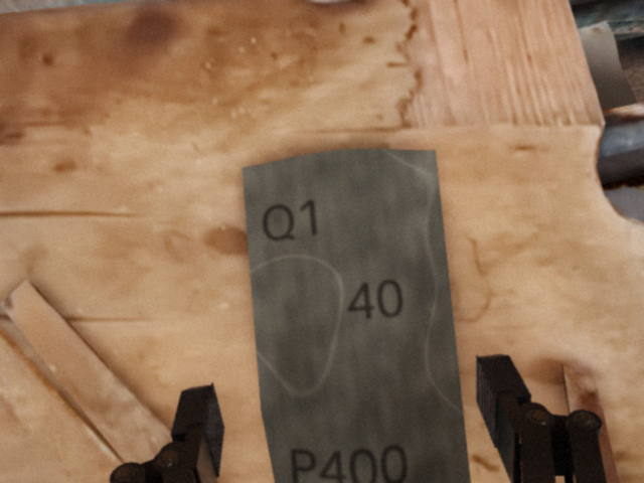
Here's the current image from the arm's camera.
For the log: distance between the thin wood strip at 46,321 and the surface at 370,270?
108 millimeters
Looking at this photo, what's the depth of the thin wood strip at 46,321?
207 millimeters
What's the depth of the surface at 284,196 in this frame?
205 millimeters
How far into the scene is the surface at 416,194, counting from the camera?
208 millimeters
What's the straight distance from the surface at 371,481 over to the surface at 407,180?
96 millimeters
